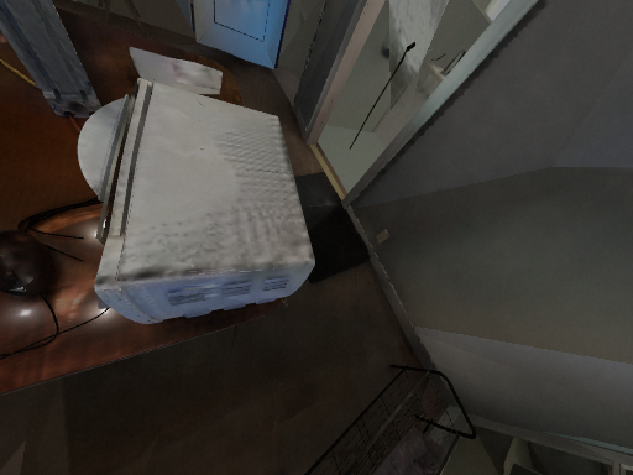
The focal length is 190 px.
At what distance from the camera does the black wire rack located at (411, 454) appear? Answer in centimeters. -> 79.1cm.
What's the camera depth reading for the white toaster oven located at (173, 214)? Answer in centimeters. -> 22.6cm.
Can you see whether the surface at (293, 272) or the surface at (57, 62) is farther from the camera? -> The surface at (57, 62).
